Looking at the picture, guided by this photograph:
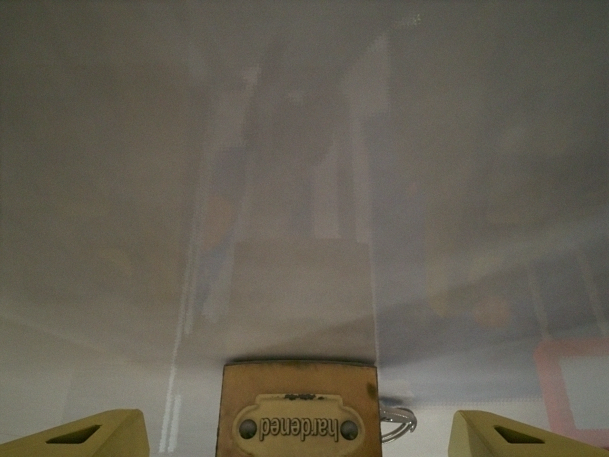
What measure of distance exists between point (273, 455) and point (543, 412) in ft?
0.30

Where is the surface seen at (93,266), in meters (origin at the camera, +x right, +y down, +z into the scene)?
(-0.026, 0.005, 0.060)

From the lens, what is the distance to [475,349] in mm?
88

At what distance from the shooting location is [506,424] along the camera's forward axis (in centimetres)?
8.1

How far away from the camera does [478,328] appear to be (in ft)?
0.26

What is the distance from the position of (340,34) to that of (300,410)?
0.238 ft

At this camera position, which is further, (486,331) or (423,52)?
(486,331)

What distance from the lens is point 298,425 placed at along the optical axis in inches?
3.40

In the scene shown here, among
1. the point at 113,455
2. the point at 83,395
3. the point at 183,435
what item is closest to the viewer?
the point at 113,455

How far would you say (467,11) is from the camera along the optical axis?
0.03 m

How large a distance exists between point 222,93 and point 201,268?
3.0 centimetres

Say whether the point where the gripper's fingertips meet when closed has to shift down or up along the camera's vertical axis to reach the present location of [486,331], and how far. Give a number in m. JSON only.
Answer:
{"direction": "up", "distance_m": 0.021}

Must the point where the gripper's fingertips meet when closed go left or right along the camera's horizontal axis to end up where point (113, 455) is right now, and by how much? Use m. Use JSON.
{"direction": "left", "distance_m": 0.029}

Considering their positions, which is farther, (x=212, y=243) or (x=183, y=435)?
(x=183, y=435)

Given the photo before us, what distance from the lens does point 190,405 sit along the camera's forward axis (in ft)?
0.44

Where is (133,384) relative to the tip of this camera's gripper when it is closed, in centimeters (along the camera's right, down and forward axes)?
(-3.9, -0.1, 1.9)

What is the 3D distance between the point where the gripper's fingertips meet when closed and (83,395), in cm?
6.3

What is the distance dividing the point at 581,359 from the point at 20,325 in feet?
0.33

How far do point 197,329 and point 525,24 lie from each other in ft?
0.21

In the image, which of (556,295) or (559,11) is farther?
(556,295)

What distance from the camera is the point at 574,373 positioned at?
0.10 metres

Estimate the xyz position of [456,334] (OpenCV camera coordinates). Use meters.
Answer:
(0.025, 0.018, 0.081)

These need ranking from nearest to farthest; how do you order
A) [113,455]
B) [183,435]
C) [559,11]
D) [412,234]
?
[559,11], [412,234], [113,455], [183,435]

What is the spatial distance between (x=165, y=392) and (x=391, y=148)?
10.2cm

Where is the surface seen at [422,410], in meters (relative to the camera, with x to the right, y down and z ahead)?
(0.033, 0.051, 0.138)

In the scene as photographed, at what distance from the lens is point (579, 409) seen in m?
0.13

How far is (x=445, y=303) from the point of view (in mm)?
69
